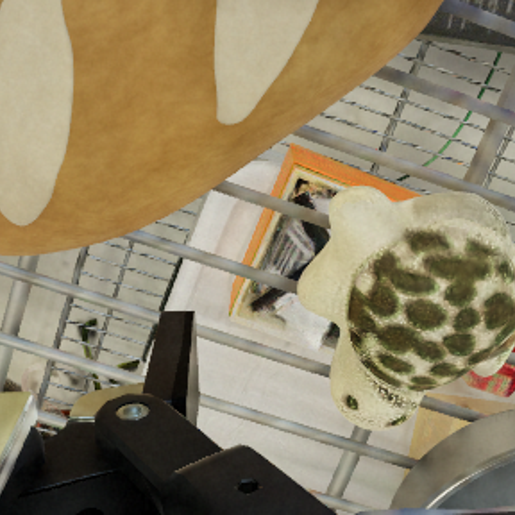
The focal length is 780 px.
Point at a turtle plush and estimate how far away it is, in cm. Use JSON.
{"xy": [419, 261], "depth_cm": 17.2}
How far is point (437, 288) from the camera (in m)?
0.172
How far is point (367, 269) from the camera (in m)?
0.175
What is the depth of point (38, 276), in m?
0.205
